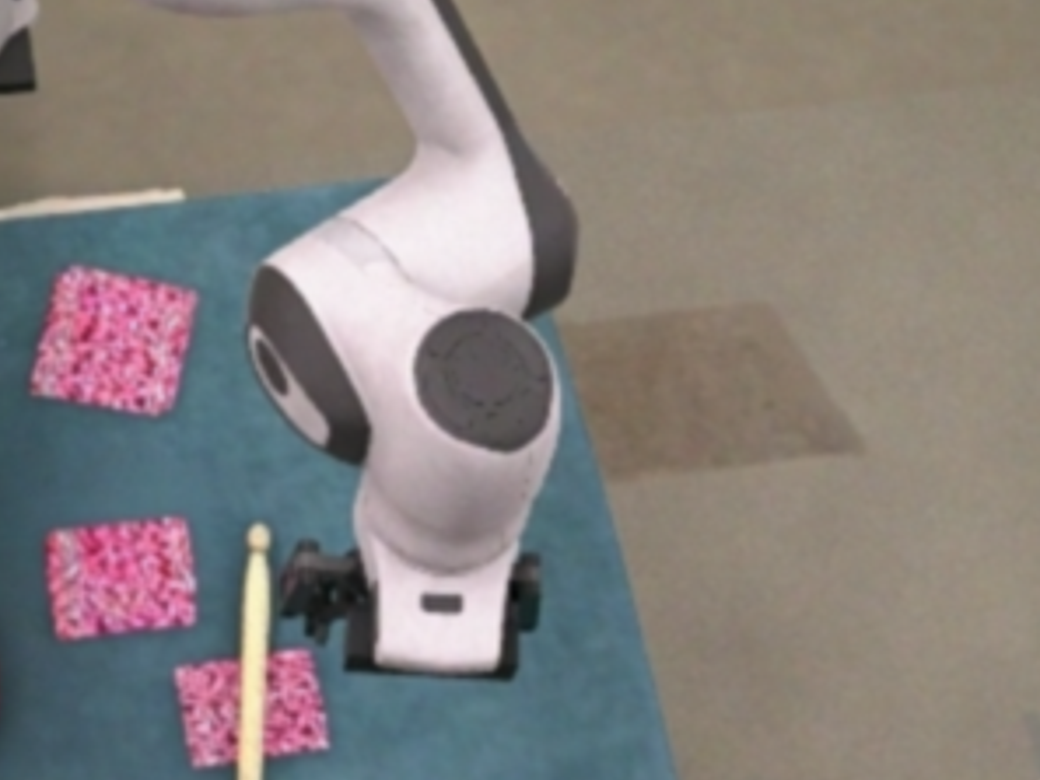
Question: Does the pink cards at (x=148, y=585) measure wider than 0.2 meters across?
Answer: no

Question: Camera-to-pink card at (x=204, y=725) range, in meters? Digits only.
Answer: 1.61

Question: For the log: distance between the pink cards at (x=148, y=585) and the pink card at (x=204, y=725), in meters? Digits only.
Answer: 0.10

